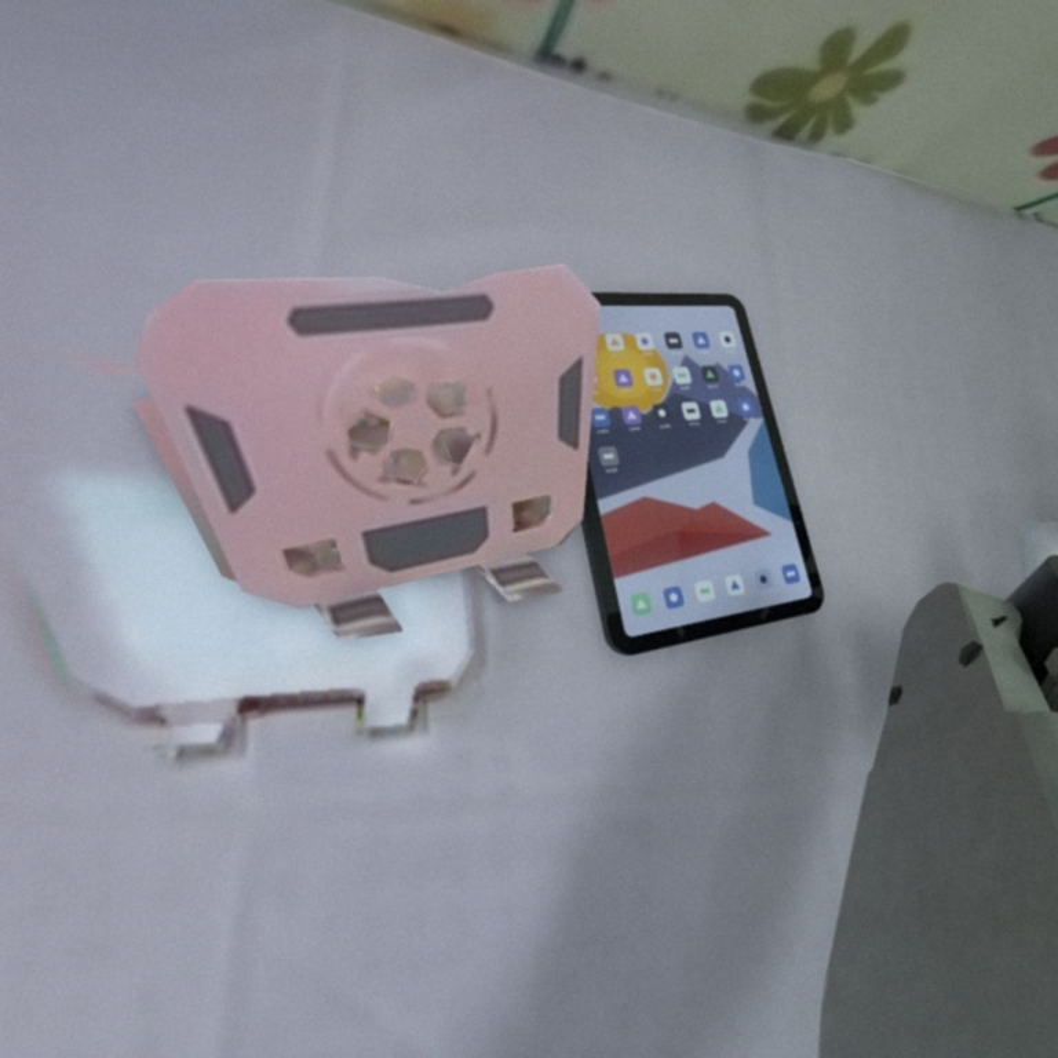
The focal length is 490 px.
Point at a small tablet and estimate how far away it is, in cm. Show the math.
Pixel: (697, 546)
Edges: (638, 293), (718, 635)
Span in the image = √((718 - 638)² + (635 - 293)²) = 351 px
True span ≈ 20.2 cm
Distance = focal length · true span / span in the image = 490 · 20.2 / 351 = 28.2 cm
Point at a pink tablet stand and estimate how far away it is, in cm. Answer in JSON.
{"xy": [252, 423], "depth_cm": 15.9}
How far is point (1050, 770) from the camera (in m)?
0.09
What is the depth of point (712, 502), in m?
0.27
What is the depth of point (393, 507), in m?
0.19
